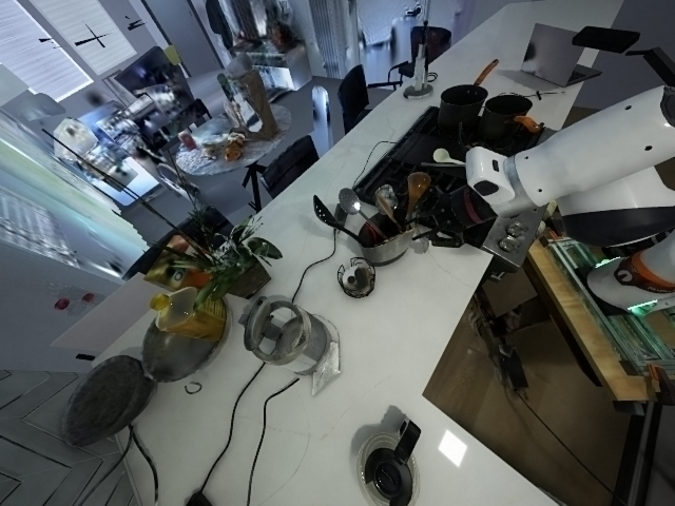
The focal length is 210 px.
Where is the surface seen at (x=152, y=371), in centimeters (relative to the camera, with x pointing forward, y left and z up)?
(60.7, 53.2, -34.1)

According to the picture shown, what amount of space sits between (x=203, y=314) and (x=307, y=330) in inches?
13.05

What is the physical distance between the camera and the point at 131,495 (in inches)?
20.92

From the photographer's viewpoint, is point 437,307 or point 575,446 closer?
point 437,307

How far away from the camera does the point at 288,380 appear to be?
616 mm

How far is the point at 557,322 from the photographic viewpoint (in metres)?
0.80

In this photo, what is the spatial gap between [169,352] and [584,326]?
1.40 meters

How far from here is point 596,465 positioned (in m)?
1.01

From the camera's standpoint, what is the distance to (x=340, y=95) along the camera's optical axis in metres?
1.43

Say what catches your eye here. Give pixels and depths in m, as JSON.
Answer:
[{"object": "glass coffee pot", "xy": [388, 453], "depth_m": 0.422}, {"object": "dark grey dish", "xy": [173, 357], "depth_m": 0.681}, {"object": "dark grey disc", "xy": [122, 402], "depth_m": 0.618}, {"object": "black griddle plate", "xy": [422, 146], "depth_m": 1.025}, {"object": "glass pitcher", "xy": [288, 333], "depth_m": 0.630}, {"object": "oil bottle", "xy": [208, 320], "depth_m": 0.600}]

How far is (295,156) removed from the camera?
127.1cm

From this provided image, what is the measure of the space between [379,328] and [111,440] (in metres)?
0.83

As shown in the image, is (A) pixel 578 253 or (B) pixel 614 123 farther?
(A) pixel 578 253

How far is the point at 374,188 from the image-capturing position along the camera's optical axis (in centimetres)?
97.4

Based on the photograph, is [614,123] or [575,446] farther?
[575,446]

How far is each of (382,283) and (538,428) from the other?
4.214 feet

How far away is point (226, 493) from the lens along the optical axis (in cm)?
51.0

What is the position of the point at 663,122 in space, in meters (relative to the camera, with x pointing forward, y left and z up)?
(0.207, -0.320, 0.128)
